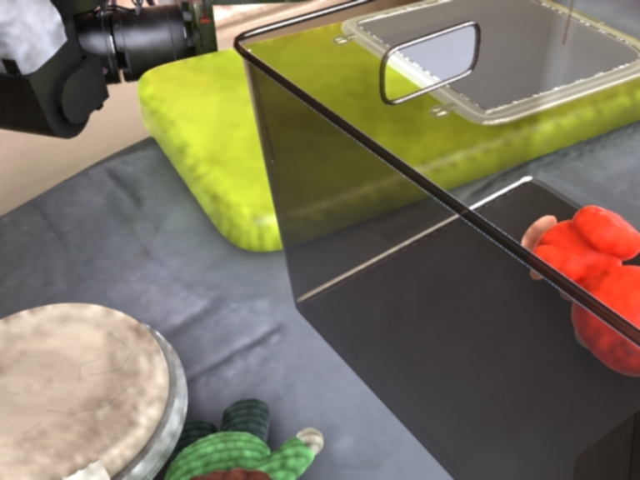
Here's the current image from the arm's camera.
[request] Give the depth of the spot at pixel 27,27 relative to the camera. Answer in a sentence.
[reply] In this image, the depth of the spot at pixel 27,27 is roughly 39.5 cm.
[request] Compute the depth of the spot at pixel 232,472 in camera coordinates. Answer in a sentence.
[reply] The spot at pixel 232,472 appears at a camera distance of 19.4 cm.
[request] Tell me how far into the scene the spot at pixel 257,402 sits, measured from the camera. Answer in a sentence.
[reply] The camera depth at the spot at pixel 257,402 is 24.5 cm.
